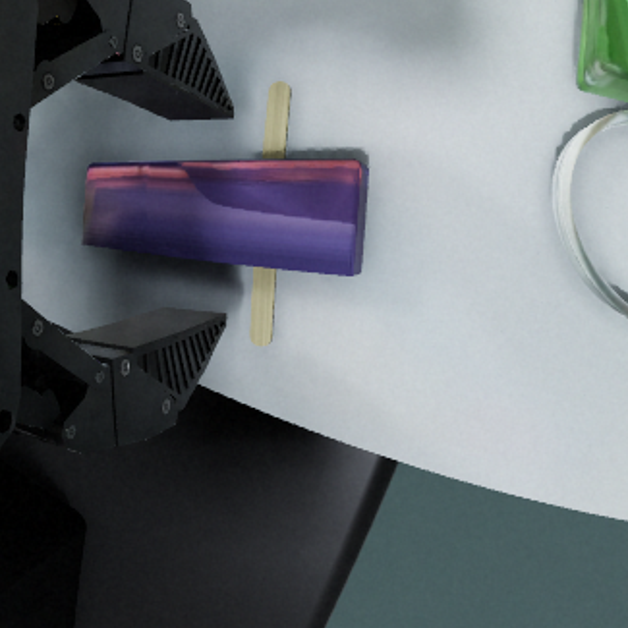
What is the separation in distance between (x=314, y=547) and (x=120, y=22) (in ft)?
1.205

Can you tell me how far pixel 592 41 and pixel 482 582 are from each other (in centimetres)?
74.0

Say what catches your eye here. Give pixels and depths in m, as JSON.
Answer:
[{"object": "grey tape roll", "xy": [607, 296], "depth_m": 0.181}]

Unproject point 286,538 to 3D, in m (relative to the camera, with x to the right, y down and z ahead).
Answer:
(-0.022, 0.168, 0.391)

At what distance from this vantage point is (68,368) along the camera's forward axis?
11.5 centimetres

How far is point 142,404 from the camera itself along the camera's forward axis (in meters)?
0.149

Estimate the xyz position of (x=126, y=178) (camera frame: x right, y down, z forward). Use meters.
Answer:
(-0.078, -0.053, 0.214)

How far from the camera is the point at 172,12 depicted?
14.0cm

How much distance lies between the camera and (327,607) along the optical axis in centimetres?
40.1

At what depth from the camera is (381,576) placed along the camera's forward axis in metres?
0.735

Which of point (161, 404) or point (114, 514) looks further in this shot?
point (114, 514)

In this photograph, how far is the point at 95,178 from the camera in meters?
0.219

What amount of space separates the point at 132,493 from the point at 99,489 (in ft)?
0.108

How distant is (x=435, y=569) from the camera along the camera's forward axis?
0.715 meters

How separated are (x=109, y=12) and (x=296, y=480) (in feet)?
1.083

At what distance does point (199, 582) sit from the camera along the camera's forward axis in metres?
0.417
